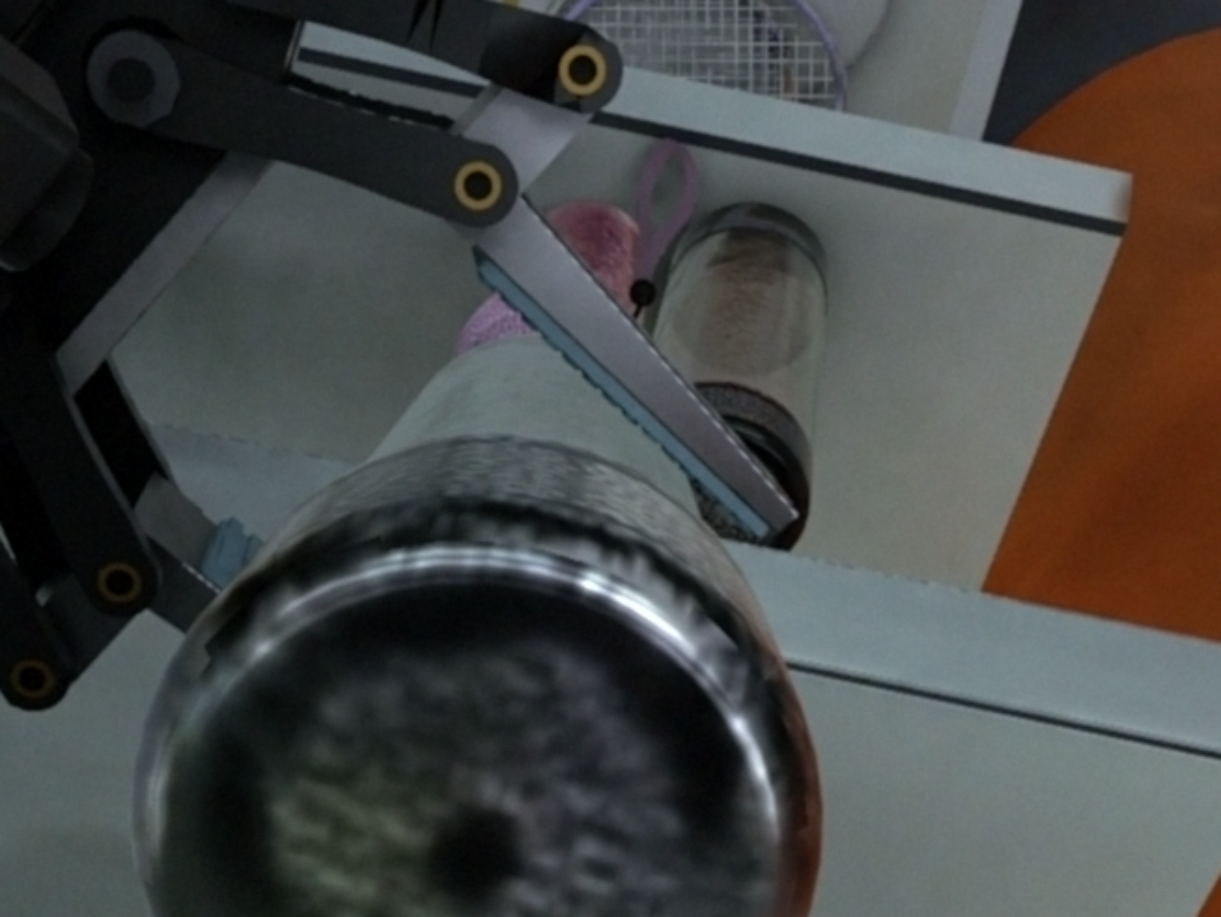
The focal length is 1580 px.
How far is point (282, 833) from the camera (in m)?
0.138
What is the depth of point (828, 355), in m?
0.759
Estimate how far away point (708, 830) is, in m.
0.137
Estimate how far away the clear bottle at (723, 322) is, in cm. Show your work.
Real size: about 6.9 cm
Endpoints: (659, 317), (823, 332)
Size in pixels = sqrt((823 - 659)^2 + (332 - 317)^2) = 165 px
Depth = focal length * real size / size in pixels = 1580 * 6.9 / 165 = 66.1 cm
